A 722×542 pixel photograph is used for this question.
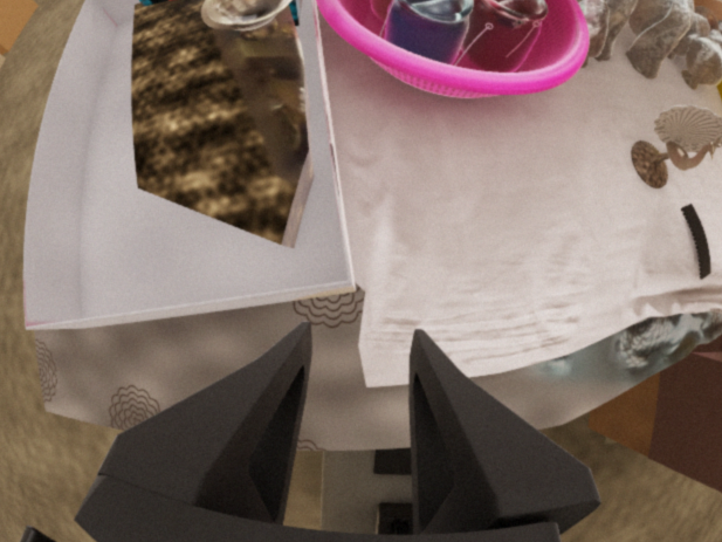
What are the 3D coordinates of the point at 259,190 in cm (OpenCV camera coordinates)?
(-7.9, -6.2, 25.6)

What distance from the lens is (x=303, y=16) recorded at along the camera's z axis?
0.358 meters

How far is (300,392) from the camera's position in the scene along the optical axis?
0.330ft

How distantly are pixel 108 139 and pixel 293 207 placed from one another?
0.307 m

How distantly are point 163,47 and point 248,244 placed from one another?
0.789 feet

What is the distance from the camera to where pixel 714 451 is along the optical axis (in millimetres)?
427

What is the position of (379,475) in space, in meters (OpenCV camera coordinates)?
(0.047, 0.537, 0.805)

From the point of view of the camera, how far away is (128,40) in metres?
0.364

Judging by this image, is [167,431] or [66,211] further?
[66,211]

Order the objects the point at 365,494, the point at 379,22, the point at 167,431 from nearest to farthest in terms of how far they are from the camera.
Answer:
1. the point at 167,431
2. the point at 379,22
3. the point at 365,494

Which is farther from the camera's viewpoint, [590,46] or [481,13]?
[590,46]

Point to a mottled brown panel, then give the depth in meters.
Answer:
(194,124), 0.263 meters

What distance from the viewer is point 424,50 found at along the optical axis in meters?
0.291

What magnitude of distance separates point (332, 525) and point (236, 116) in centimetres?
98.7

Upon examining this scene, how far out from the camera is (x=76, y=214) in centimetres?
32.4

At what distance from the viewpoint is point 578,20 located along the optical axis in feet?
0.863

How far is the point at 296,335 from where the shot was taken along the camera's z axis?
9.8 centimetres

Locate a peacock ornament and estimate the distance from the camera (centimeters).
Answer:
[689, 129], 25.7 centimeters

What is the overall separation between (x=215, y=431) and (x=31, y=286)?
366mm
